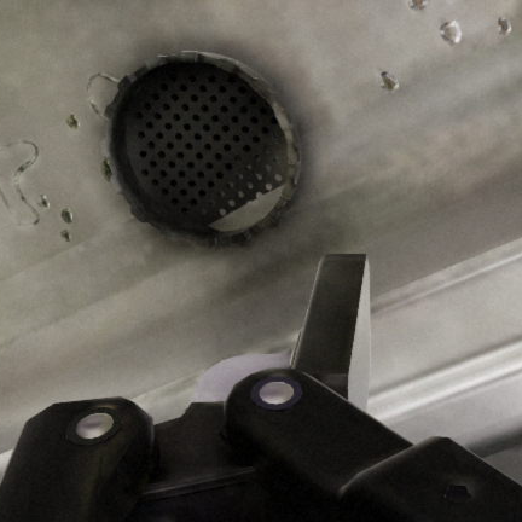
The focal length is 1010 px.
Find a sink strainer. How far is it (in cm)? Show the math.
Pixel: (172, 163)
Opposite edges: (101, 149), (300, 149)
Apparent span = 300 - 101 = 199 px
Physical span ≈ 7.6 cm
Distance = focal length * physical span / apparent span = 1010 * 7.6 / 199 = 38.6 cm
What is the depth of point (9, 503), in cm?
9.4
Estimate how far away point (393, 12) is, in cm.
35.7
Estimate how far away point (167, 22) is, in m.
0.38
